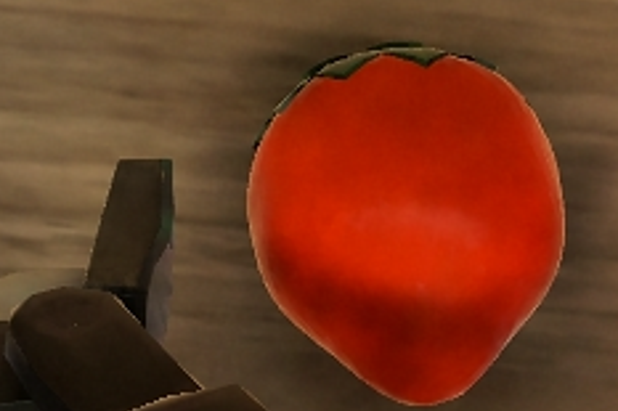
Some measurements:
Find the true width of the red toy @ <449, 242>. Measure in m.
0.042 m, roughly.
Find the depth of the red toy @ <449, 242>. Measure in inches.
It's roughly 5.9 in from the lens.
